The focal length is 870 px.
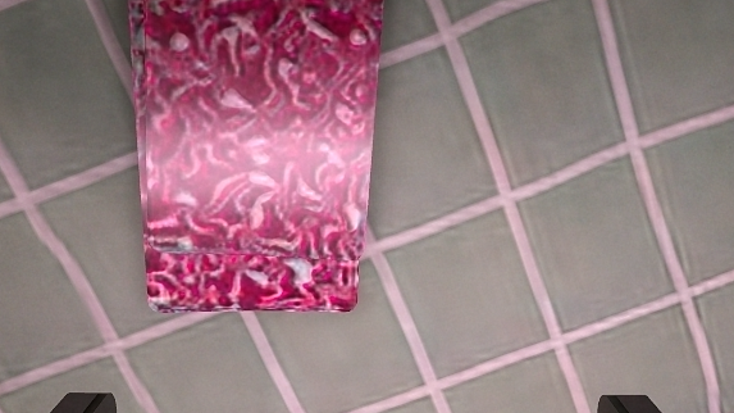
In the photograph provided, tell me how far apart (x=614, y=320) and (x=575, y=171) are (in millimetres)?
47

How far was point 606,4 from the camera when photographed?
0.22 metres

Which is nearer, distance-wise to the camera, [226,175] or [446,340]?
[226,175]

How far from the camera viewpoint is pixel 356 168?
222 mm

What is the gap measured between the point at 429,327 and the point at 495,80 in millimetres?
72

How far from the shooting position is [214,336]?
0.794 ft

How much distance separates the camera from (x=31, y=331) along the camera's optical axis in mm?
238

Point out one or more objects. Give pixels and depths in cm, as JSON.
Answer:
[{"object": "pink patterned rectangle", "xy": [331, 289], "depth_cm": 23.5}]

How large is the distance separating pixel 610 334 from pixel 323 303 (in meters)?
0.08

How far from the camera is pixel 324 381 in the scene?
249mm

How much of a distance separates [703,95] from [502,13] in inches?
2.28

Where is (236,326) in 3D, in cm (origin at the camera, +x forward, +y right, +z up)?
(24.1, -3.6, -3.3)

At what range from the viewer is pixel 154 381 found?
0.807ft

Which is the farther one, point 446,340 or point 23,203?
point 446,340

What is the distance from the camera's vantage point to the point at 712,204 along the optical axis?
237mm

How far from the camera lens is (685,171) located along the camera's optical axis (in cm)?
23.3

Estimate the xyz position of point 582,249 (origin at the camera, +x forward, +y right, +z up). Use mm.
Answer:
(240, 59, -12)
